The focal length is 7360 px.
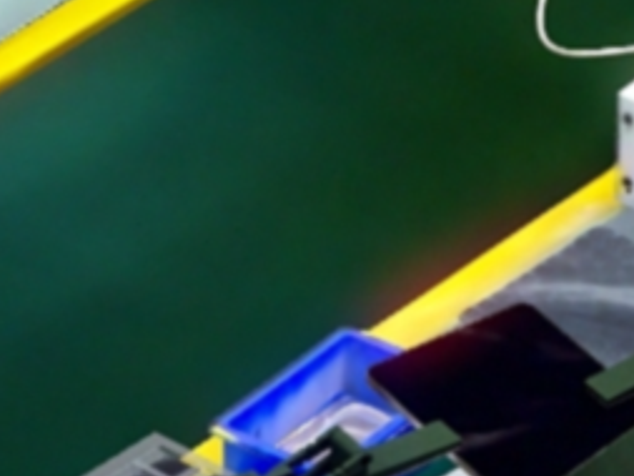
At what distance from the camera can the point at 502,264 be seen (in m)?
4.984

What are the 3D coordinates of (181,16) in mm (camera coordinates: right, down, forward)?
(-97, -159, 5267)

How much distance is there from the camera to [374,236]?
5.027 m

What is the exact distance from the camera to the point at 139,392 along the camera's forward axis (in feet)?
15.962

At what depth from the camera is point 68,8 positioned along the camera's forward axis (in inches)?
207.05

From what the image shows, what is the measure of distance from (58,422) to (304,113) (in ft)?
1.369

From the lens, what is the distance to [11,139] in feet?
16.817

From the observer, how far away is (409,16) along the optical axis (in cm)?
527.2

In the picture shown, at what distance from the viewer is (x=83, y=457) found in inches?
189.01

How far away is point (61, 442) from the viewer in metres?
4.815

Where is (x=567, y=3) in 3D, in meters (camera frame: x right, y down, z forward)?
(0.180, -0.168, 5.289)

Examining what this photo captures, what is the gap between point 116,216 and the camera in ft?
16.549

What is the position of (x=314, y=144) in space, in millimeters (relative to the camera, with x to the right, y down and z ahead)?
(-2, -65, 5126)

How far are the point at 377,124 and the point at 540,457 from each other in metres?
0.684
